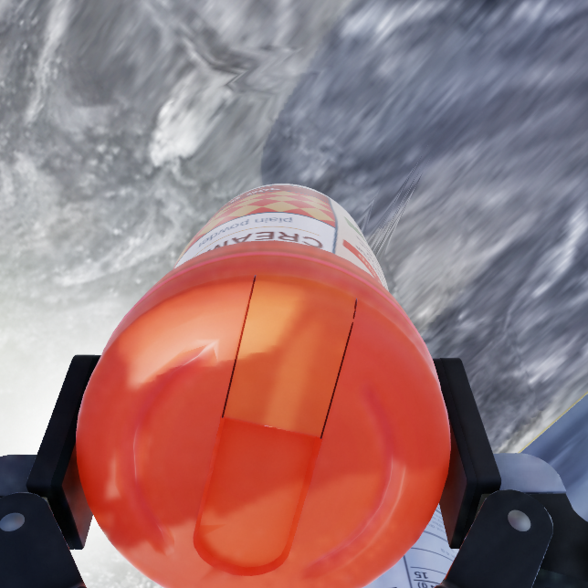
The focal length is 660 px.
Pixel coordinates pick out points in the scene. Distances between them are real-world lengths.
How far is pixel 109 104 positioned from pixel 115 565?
0.262 m

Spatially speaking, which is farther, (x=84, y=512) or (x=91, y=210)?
(x=91, y=210)

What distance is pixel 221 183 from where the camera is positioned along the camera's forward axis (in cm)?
33.0

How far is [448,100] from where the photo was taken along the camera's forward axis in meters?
0.320

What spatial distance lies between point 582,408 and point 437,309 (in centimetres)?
106.2

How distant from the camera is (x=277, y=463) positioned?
0.123 meters

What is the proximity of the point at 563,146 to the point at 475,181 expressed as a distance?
4.5 cm

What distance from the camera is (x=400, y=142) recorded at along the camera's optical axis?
0.325m

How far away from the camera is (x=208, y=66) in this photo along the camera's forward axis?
12.44 inches

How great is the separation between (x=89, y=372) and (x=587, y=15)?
28.5cm

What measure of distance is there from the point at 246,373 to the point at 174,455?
21 millimetres

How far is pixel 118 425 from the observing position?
0.391 feet

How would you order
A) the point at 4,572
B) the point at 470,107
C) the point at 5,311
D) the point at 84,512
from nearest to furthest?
the point at 4,572 → the point at 84,512 → the point at 470,107 → the point at 5,311

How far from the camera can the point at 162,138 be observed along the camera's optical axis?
1.065ft

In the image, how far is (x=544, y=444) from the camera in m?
1.293

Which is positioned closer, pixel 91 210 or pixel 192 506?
pixel 192 506

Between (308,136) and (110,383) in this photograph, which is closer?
(110,383)

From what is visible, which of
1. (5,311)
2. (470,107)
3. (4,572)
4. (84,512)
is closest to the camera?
(4,572)

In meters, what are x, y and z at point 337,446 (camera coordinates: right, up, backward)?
(0.008, -0.028, -0.119)

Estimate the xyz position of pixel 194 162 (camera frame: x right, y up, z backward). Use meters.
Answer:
(-0.049, 0.064, -0.328)

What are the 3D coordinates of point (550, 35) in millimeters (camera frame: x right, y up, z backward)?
(119, 120, -312)

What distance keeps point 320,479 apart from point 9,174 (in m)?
0.271

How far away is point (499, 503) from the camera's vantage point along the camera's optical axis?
113 mm
